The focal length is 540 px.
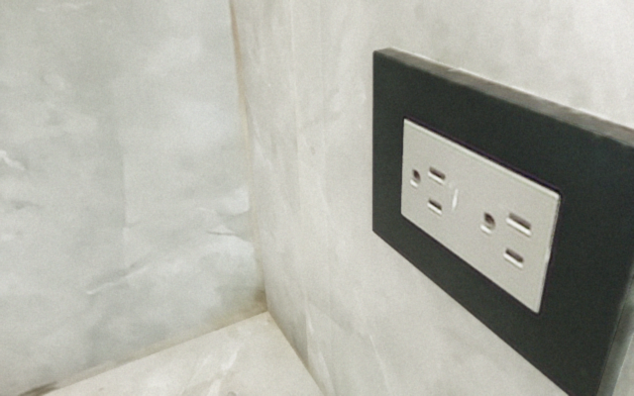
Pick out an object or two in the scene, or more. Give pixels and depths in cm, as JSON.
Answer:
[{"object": "wall socket", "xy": [558, 239], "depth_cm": 14.9}]

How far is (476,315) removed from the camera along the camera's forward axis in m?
0.192

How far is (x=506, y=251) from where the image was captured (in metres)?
0.168

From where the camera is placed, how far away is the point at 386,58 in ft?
0.654

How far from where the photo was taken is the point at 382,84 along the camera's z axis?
206 mm

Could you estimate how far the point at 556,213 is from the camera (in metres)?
0.147

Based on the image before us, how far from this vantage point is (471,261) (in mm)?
186

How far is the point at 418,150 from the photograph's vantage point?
0.643 ft

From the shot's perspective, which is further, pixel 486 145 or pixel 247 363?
pixel 247 363

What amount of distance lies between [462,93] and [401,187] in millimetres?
55

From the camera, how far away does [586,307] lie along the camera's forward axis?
14.7cm

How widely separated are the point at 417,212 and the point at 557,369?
0.072 m

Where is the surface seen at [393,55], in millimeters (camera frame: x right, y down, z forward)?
(28, -52, 198)

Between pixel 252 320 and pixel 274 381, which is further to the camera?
pixel 252 320

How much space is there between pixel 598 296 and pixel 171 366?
369 mm

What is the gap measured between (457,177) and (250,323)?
0.336 meters

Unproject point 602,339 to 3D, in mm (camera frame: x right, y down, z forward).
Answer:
(76, 38, 145)

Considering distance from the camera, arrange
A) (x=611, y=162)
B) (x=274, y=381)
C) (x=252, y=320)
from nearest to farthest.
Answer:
1. (x=611, y=162)
2. (x=274, y=381)
3. (x=252, y=320)
